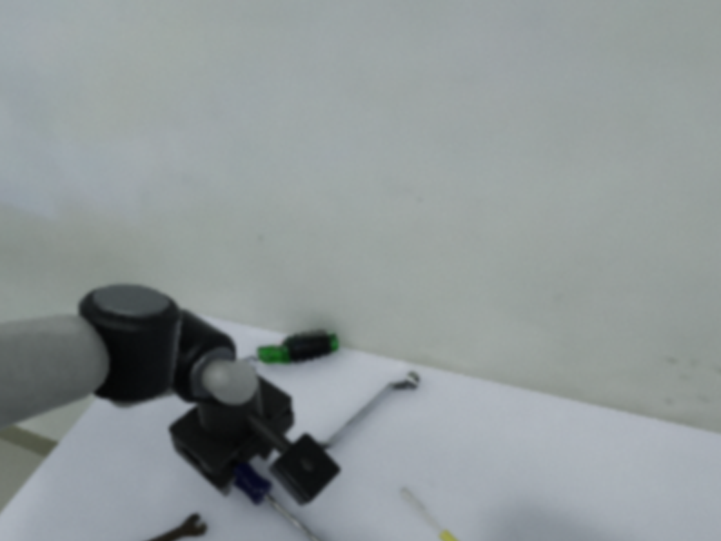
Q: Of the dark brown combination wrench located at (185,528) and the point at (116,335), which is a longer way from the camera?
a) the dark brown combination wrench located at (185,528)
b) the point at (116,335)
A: a
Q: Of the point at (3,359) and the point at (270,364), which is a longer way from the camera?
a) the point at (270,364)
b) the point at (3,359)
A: a
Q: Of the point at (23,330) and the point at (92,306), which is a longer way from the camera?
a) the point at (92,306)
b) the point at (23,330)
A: a
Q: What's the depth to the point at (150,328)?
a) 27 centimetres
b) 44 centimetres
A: a
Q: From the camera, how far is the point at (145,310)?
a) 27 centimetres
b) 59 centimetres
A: a
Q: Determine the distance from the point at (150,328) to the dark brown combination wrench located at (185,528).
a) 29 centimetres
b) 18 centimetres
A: a
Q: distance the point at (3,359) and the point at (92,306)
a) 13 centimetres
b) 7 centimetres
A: b
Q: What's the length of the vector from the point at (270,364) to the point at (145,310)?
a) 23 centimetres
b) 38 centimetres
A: b
